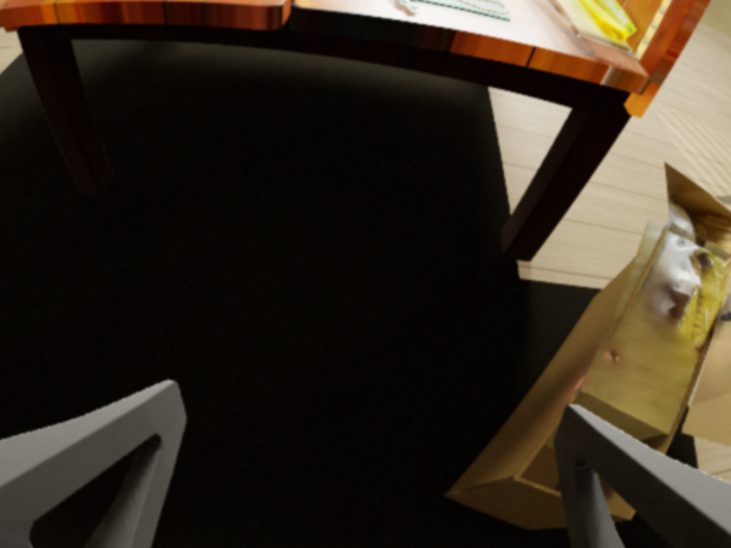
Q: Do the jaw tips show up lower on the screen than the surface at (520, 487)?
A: No
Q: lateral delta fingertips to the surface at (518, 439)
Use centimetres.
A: right: 14.8
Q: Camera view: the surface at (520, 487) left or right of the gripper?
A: right
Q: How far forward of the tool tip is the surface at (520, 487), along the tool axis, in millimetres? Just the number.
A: 178
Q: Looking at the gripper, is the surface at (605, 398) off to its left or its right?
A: right
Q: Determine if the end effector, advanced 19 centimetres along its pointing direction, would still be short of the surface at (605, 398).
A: Yes
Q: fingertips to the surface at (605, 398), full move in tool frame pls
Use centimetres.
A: right: 22.7 / down: 22.4 / forward: 24.2
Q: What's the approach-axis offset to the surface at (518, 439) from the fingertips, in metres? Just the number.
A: 0.268
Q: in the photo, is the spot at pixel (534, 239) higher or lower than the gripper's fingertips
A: Higher
